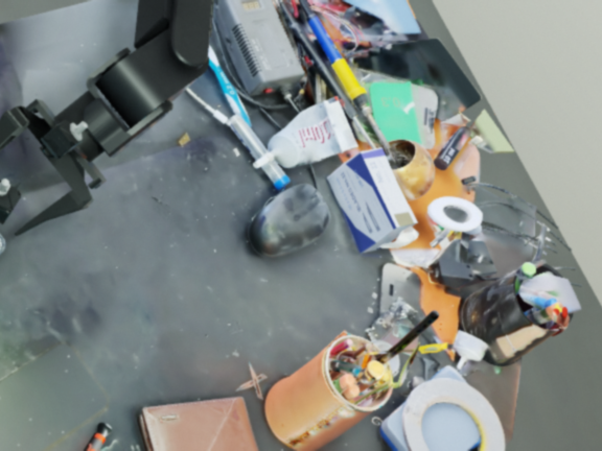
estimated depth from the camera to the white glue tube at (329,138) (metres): 2.3
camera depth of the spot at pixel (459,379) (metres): 2.3
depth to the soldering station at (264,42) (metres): 2.3
